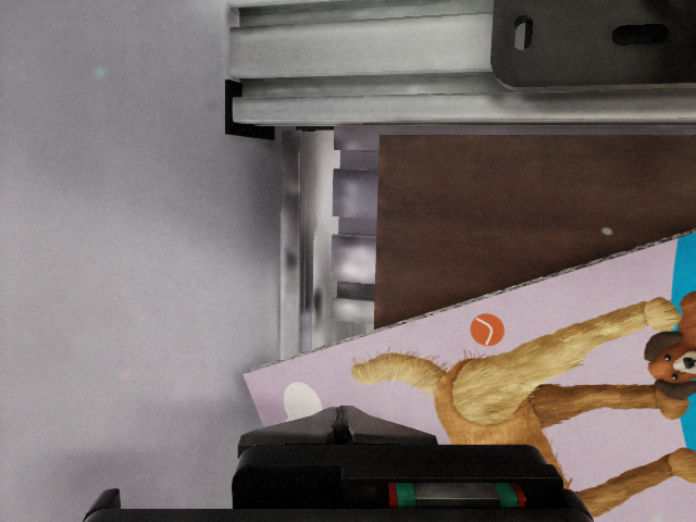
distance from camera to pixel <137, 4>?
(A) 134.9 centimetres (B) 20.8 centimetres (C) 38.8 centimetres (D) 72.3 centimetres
B
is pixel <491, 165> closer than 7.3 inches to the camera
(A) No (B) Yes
A
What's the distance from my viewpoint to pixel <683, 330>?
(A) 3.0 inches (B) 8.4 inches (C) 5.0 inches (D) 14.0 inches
B
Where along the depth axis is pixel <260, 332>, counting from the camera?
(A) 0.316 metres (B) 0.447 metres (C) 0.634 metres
A
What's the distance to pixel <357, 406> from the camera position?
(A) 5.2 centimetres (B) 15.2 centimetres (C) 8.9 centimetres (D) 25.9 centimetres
D
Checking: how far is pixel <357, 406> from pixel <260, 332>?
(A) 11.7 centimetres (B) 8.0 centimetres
B
